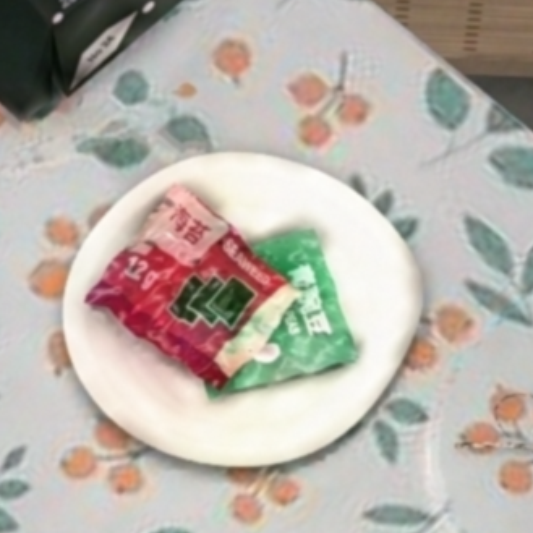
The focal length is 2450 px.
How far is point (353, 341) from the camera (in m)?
1.501
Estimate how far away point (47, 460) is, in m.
1.470
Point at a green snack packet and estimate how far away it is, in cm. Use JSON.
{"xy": [294, 256], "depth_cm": 151.6}
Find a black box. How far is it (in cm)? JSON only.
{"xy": [110, 7], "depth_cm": 152.5}
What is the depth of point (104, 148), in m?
1.547
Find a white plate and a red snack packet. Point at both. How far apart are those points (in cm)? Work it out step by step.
White plate: at (302, 425), depth ≈ 147.2 cm
Red snack packet: at (201, 302), depth ≈ 148.2 cm
Gap across the image ≈ 9.6 cm
Depth gap = 148.2 - 147.2 = 1.0 cm
Straight-line distance = sqrt(gap across the image^2 + depth gap^2) = sqrt(9.6^2 + 1.0^2) = 9.7 cm
